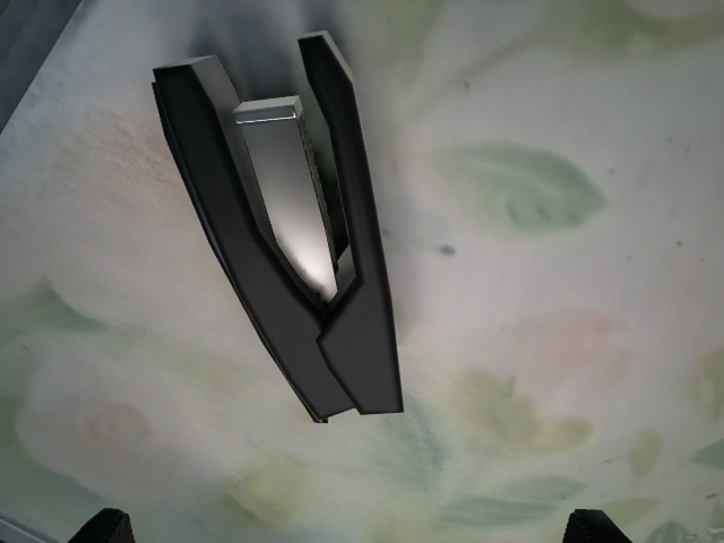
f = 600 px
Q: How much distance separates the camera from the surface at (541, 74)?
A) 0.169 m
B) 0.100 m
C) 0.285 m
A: A
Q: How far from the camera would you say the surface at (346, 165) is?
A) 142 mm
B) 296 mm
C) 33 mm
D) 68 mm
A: A
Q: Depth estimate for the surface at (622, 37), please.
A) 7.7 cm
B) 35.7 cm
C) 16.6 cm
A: C
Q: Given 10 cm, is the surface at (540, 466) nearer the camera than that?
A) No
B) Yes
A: A
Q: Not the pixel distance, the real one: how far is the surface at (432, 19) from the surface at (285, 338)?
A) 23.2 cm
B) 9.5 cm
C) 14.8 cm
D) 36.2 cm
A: B
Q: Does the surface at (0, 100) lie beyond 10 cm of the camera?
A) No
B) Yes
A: B
